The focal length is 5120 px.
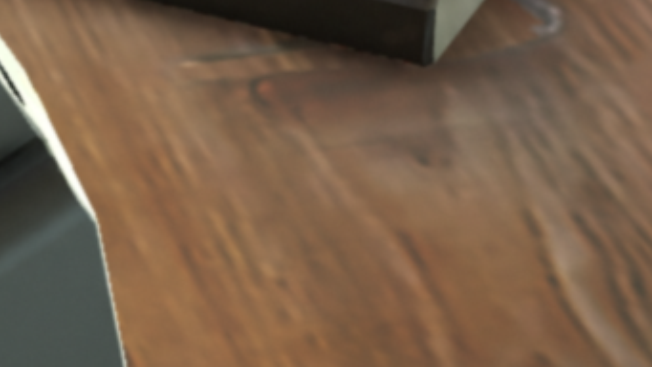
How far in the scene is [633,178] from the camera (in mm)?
951

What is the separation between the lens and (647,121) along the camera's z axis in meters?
0.968

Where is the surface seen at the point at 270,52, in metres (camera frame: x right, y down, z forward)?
(-0.011, -0.025, 0.985)

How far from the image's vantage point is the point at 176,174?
94.6cm

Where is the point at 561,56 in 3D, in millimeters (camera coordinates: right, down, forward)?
(45, -25, 988)

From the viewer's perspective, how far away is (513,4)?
1.004 m

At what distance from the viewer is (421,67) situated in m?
0.982

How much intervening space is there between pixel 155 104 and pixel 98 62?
19mm

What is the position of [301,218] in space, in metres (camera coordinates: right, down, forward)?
(-0.005, 0.006, 0.934)

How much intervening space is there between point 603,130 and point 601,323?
6.6 centimetres

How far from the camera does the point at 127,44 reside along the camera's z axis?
985 mm

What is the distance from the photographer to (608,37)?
99.5 centimetres

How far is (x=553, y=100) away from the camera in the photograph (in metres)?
0.974

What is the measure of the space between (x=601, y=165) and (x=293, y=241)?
0.212ft

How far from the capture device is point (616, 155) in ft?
3.141
